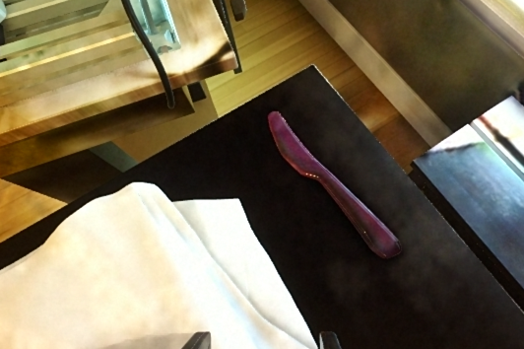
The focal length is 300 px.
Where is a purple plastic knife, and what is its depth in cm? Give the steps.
Location: (373, 231)
Edges: (268, 122), (394, 255)
Span in the image = √((394 − 268)² + (255 − 122)²) = 183 px
True span ≈ 17.1 cm
Depth = focal length × true span ÷ span in the image = 300 × 17.1 ÷ 183 = 28.0 cm
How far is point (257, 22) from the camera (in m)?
1.31
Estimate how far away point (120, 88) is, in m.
0.33
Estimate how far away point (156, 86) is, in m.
0.34
